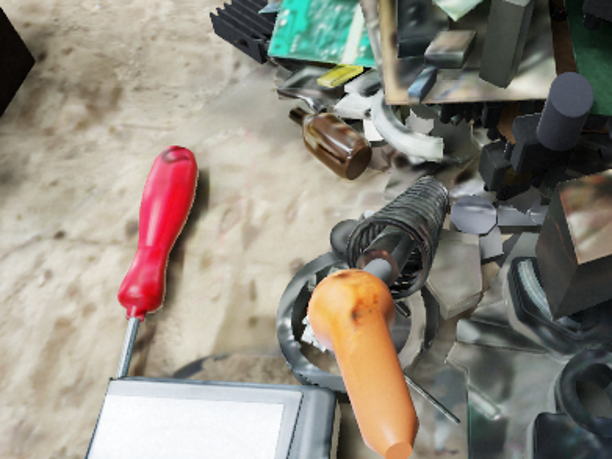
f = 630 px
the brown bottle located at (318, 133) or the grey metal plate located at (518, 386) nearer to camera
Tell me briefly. The grey metal plate sits closer.
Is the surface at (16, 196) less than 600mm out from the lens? Yep
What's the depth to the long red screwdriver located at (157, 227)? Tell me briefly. 378mm or so.
